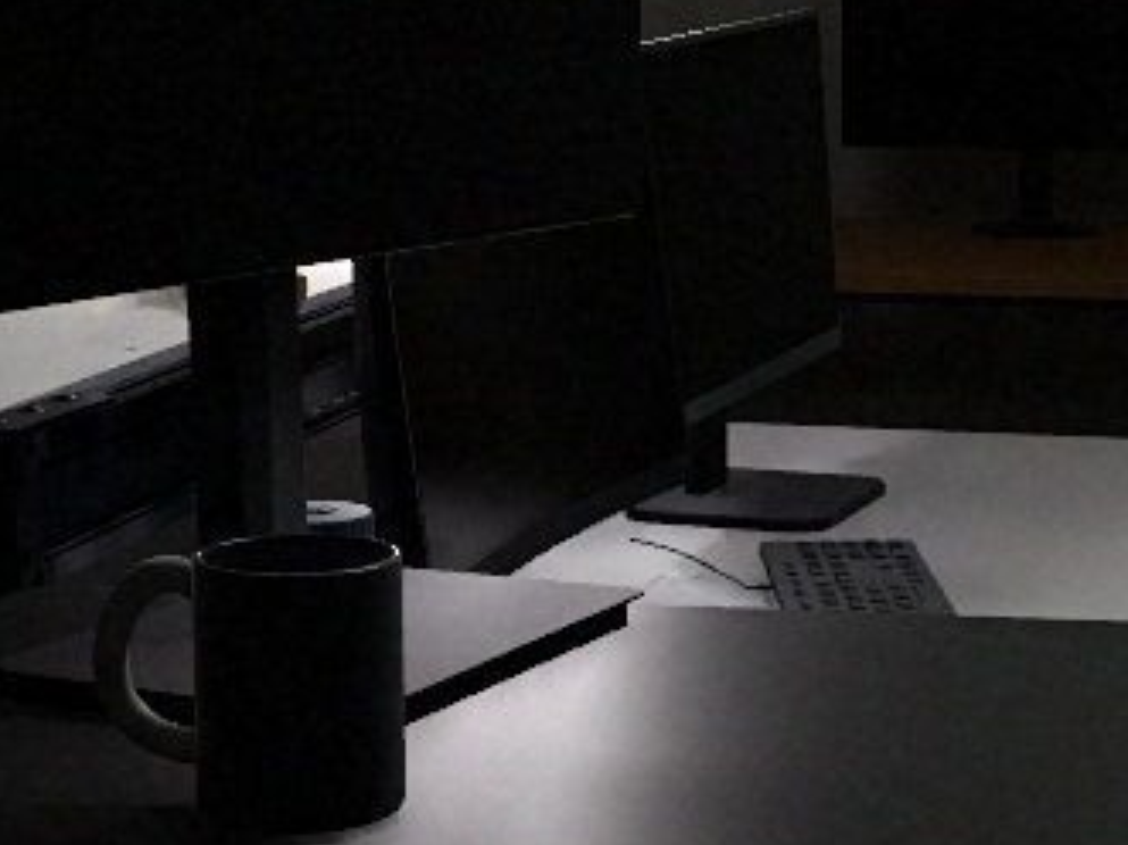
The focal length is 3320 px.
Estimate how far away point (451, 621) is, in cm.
156.0
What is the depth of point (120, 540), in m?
1.987
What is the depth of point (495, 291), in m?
2.222
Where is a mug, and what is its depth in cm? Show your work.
Position in the image: (308, 764)
Opposite edges: (96, 683), (404, 683)
Apparent size = 404 - 96 = 308 px
True size ≈ 12.7 cm
Depth = focal length · true size / apparent size = 3320 · 12.7 / 308 = 136.9 cm
